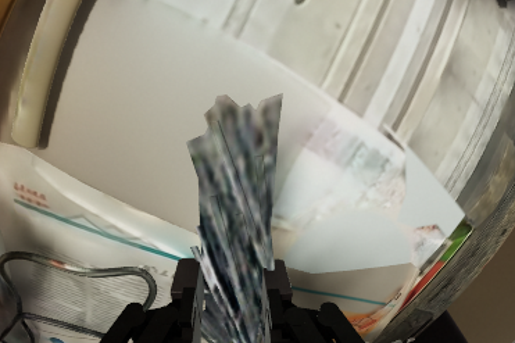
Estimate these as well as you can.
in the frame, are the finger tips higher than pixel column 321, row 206 Nope
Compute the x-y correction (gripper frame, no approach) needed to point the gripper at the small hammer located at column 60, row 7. Left by 8.5 cm, up by 11.0 cm
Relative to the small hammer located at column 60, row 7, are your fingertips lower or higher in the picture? Lower
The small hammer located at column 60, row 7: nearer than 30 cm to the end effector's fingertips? Yep
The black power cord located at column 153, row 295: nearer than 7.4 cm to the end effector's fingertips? Nope
